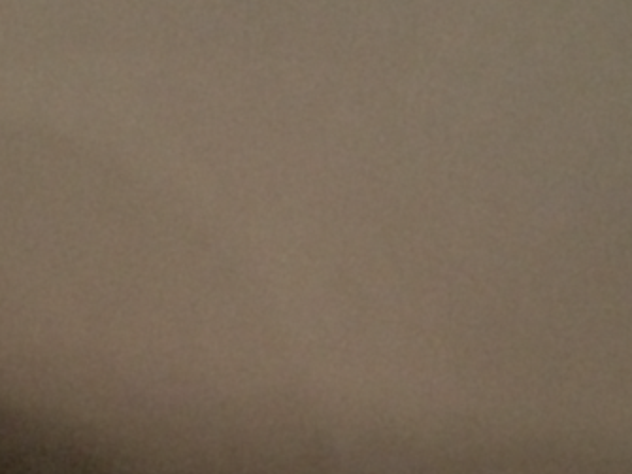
Give me the depth of the spot at [400, 150].
Answer:
16.2 centimeters.
camera to the spot at [580, 269] distance pls
Answer:
16.3 centimeters.
Tell me if the spot at [0, 439] is beyond 30 centimeters from the camera.
Answer:
No.
What's the spatial distance between the spot at [502, 216] and the spot at [580, 269]?
Answer:
0.8 centimeters.
What distance separates the spot at [261, 133] from the camera?
Answer:
16.2 centimeters.
Need depth of the spot at [502, 216] from the camera.
Answer:
16.2 centimeters.
